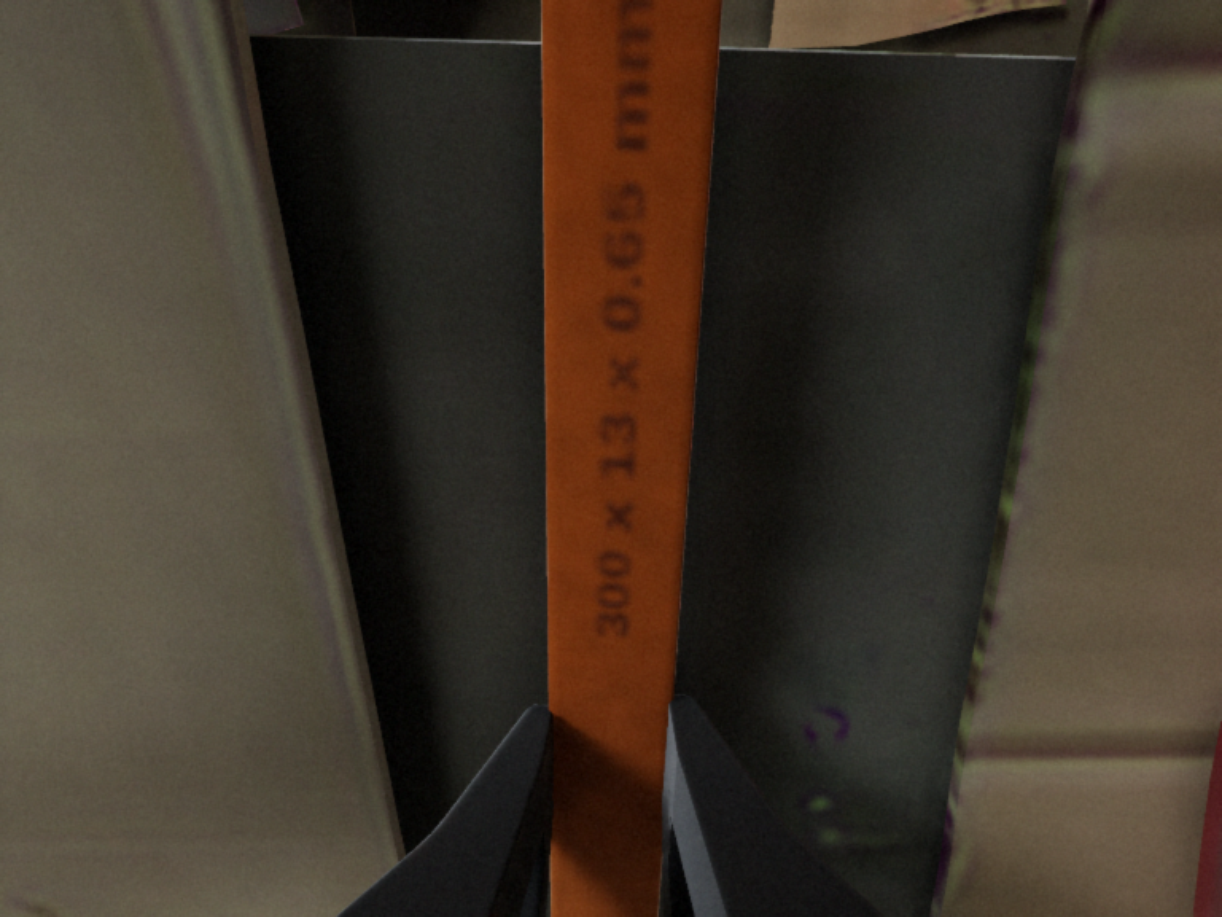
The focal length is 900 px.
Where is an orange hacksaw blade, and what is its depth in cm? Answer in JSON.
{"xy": [626, 406], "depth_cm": 8.8}
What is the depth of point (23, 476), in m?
0.10
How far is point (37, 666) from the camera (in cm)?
11.2
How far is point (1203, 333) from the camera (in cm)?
9.3
